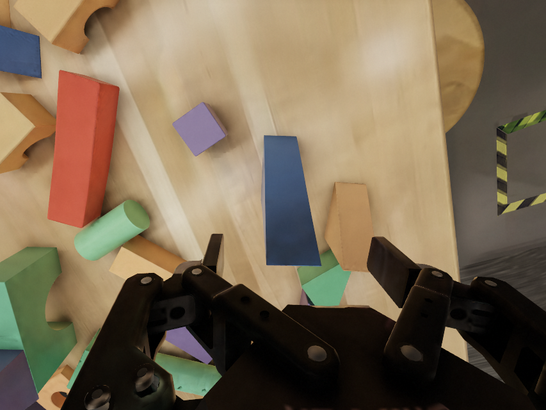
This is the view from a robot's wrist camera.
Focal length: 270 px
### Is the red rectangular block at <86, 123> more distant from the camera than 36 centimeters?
Nope.

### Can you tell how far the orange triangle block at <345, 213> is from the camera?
29.9 centimeters.

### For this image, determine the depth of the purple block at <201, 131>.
25.2 centimeters.

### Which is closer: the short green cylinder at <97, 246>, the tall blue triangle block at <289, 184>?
The tall blue triangle block.

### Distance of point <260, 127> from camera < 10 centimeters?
Nope.

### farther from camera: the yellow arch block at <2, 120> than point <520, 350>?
Yep.

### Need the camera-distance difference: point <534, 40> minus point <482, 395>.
118.1 centimeters.

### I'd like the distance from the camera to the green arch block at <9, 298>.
25.2 centimeters.

